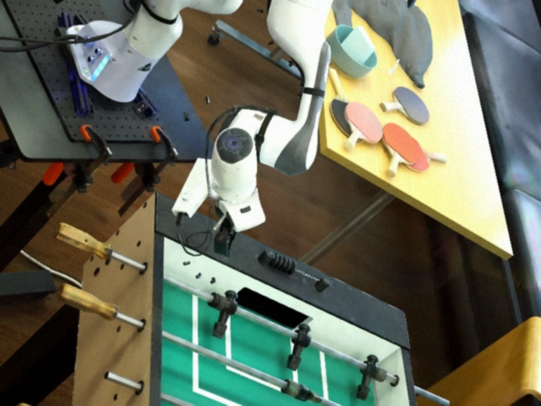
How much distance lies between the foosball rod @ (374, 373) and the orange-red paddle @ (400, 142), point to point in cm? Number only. 103
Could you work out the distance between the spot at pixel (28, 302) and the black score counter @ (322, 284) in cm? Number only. 101
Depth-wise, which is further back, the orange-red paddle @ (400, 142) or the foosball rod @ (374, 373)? orange-red paddle
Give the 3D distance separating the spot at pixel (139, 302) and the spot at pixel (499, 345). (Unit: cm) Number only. 179
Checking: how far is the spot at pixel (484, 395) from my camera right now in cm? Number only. 373
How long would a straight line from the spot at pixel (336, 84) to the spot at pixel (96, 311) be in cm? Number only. 148
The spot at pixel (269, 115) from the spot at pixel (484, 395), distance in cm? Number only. 178
